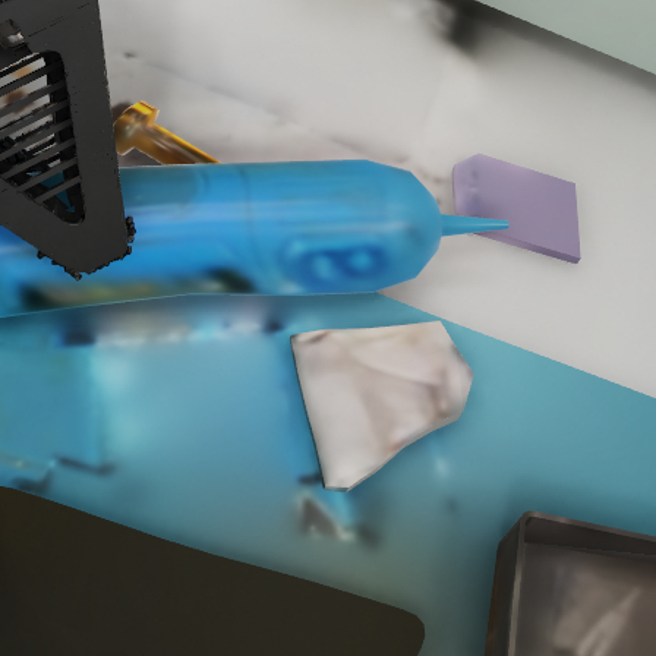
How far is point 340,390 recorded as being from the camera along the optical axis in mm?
321

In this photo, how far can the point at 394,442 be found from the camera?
31.6cm

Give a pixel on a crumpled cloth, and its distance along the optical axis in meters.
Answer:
(399, 394), 0.322 meters

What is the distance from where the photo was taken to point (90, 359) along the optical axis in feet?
1.045

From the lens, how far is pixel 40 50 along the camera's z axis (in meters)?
0.258

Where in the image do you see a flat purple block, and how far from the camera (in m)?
[551,229], 0.370 m

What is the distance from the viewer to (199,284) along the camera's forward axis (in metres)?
0.317

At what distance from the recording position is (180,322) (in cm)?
32.9

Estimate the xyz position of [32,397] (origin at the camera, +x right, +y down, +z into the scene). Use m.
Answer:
(-0.081, 0.018, 0.310)

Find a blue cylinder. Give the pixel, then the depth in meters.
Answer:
[237, 227], 0.303 meters

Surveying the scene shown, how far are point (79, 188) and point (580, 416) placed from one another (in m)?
0.167

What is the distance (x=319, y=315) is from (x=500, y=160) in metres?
0.097

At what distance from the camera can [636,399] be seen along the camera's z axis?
13.55 inches

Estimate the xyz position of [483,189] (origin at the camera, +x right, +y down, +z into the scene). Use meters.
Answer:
(0.056, -0.050, 0.373)

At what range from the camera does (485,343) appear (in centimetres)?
34.4

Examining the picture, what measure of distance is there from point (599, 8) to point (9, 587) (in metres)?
0.286

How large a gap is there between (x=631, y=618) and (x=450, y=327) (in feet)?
0.336
